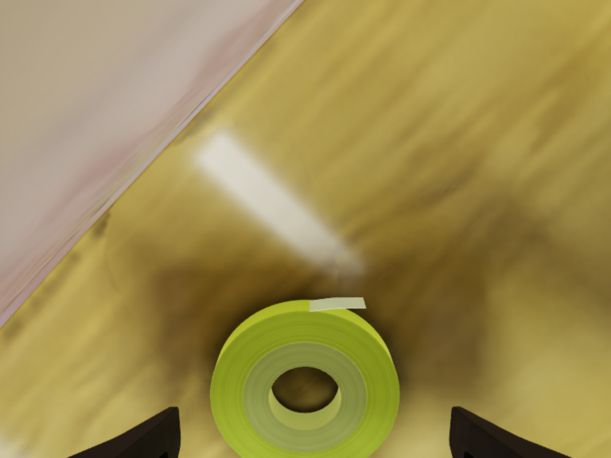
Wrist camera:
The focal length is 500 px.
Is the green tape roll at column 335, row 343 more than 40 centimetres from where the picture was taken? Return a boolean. false
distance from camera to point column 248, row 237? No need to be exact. 18 centimetres
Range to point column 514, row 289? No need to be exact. 18 centimetres
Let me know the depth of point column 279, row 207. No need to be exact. 17 centimetres
